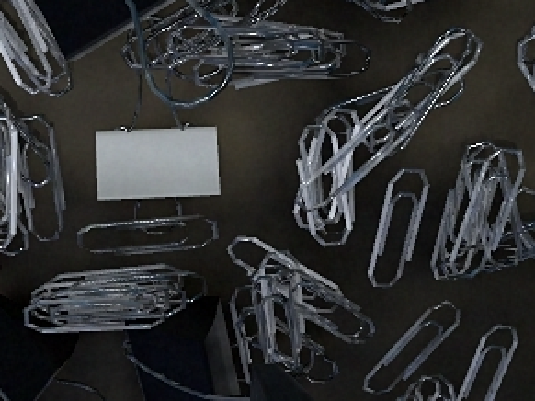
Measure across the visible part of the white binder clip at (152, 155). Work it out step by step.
Physical size ≈ 2.0 cm
Opposite edges: (112, 130), (214, 194)
Apparent size = √((214 − 112)² + (194 − 130)²) = 120 px
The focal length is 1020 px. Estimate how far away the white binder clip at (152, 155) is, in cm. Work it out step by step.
Distance from the camera = focal length × physical size ÷ apparent size = 1020 × 2.0 ÷ 120 = 17.0 cm
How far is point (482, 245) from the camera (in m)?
0.17
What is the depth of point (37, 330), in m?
0.18
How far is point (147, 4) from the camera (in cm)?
14.6
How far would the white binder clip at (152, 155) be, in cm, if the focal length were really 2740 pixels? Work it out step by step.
Distance from the camera = focal length × physical size ÷ apparent size = 2740 × 2.0 ÷ 120 = 45.7 cm
